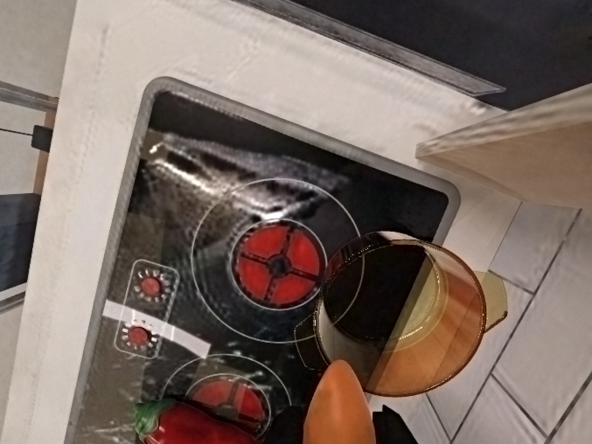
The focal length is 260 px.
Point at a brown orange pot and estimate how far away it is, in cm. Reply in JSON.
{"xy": [361, 319], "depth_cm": 16.9}
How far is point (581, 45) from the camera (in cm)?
26.7
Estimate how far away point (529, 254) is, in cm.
14.5
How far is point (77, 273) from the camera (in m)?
0.168
